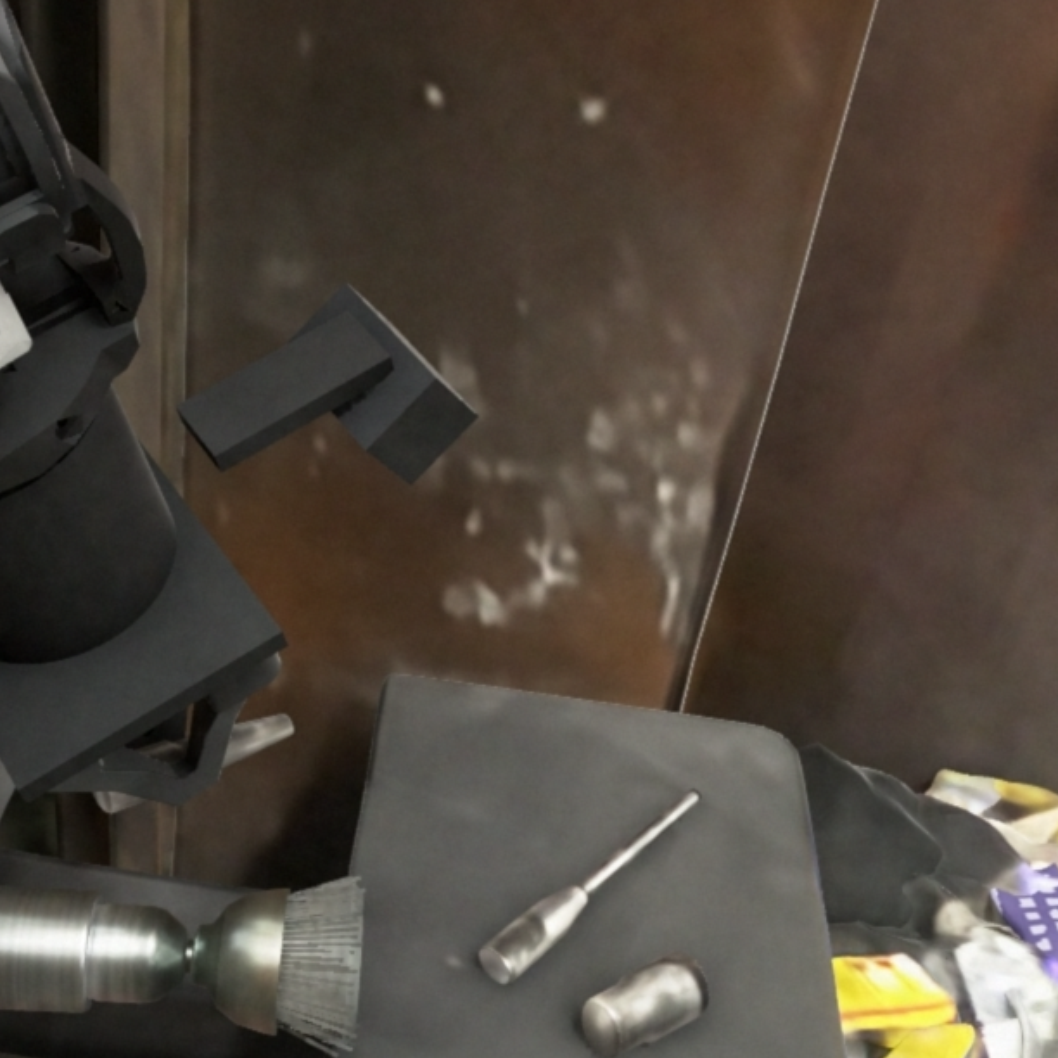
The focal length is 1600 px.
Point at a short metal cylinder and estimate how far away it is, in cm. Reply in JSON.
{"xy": [671, 1000], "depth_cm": 51.5}
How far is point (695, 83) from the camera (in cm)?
53.2
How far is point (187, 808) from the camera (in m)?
0.754
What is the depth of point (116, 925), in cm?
46.8
